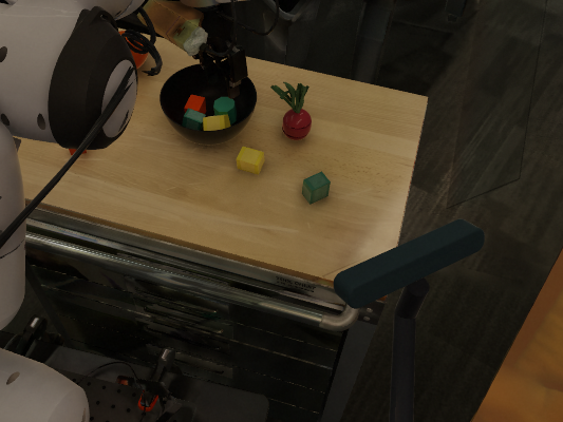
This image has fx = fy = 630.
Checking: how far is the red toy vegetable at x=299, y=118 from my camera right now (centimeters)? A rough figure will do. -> around 110 cm
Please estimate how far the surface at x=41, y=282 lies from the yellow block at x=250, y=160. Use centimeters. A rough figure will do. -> around 54 cm
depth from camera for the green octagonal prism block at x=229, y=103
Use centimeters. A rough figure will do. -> around 113 cm
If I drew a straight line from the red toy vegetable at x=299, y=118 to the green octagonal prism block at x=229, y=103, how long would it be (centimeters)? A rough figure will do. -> around 13 cm
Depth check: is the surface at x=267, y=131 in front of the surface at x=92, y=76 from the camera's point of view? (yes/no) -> no
